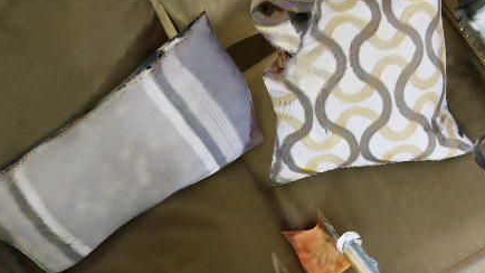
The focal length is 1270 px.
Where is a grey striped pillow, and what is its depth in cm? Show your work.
Location: (177, 143)
Opposite edges: (12, 245), (240, 70)
Size in pixels = √((240 - 12)² + (245 - 70)²) = 287 px
Physical size ≈ 60.3 cm
Depth = focal length · physical size / size in pixels = 1270 · 60.3 / 287 = 266.8 cm
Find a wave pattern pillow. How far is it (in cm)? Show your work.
Location: (345, 106)
Opposite edges: (265, 83), (445, 56)
Size in pixels = √((445 - 265)² + (83 - 56)²) = 182 px
Physical size ≈ 38.8 cm
Depth = focal length · physical size / size in pixels = 1270 · 38.8 / 182 = 270.7 cm
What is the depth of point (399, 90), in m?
2.65
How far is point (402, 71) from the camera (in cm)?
265.0
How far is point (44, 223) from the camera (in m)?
2.66
